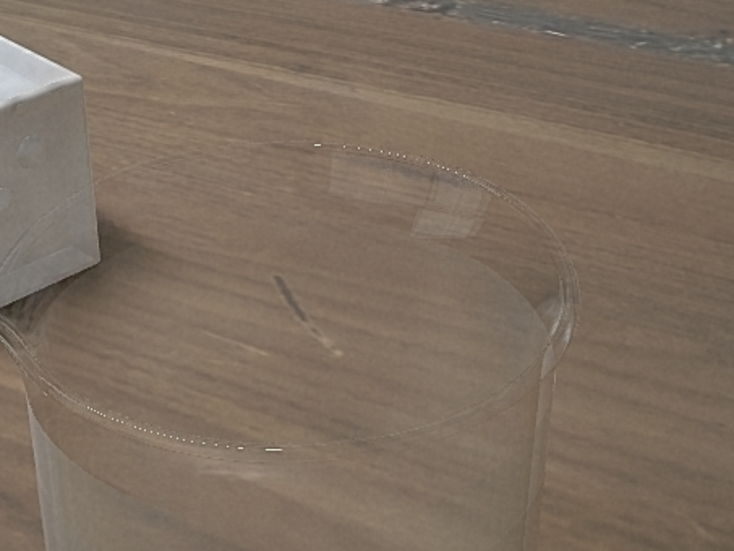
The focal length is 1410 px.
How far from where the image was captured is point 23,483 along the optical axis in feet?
0.948

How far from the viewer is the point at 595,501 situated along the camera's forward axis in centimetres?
29.0

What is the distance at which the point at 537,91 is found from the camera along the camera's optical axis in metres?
0.455

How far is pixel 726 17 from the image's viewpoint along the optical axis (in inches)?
20.00

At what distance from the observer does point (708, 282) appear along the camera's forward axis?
0.361 metres

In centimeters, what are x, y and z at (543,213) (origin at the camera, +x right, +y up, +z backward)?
(4.7, 1.7, -38.9)

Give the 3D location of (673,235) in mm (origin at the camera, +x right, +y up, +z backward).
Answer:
(79, 10, -380)

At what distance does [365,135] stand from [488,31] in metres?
0.091

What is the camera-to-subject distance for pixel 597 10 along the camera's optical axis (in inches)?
20.18

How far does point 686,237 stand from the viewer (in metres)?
0.379

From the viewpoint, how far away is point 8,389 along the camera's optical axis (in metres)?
0.316

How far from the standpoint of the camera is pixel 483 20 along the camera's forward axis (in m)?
0.505

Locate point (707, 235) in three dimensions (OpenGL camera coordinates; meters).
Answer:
(0.088, 0.010, -0.380)

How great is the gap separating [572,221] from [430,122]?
0.226 ft
